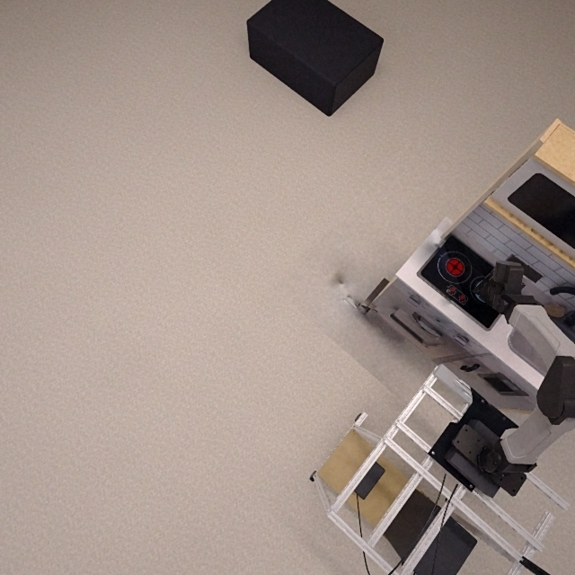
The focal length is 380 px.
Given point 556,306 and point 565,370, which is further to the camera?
point 556,306

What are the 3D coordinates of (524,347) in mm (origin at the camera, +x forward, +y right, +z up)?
(1207, 754, -190)

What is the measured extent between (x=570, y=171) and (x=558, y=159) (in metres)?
0.033

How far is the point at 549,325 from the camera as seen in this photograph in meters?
0.811

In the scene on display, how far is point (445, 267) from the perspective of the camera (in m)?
1.209

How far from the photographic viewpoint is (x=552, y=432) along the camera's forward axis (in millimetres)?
775

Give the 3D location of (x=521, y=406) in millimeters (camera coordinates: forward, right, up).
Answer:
(1286, 795, -404)

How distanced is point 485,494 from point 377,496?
1.760 ft

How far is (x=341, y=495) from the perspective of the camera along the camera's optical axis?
1075 millimetres

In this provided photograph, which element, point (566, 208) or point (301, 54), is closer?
point (566, 208)

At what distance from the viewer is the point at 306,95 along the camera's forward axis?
2.031 m

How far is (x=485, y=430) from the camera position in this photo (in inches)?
41.71

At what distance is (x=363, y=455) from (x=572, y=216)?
112.8 cm

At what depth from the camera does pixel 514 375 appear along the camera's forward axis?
3.793 feet

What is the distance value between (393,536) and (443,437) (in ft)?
1.683

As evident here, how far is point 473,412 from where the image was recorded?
3.665 ft

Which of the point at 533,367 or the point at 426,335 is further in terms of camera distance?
the point at 426,335

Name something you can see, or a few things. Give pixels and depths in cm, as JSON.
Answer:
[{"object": "oven door", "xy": [393, 307], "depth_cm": 143.3}]
